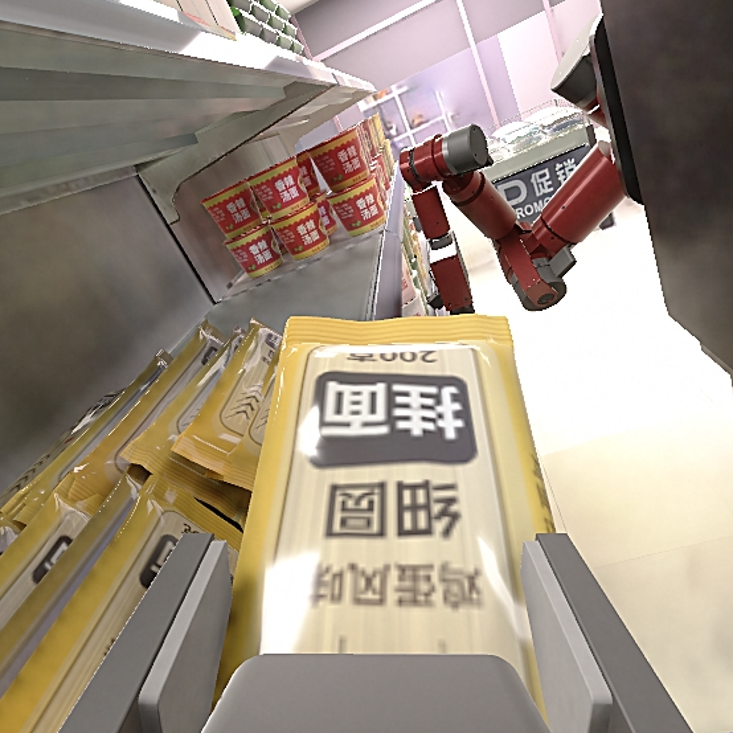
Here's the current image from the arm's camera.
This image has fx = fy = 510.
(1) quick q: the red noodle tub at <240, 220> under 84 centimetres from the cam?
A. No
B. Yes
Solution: A.
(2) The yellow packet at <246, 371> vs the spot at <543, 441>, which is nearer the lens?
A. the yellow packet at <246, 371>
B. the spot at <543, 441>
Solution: A.
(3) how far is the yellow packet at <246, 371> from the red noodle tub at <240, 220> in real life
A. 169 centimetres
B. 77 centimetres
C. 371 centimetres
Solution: B.
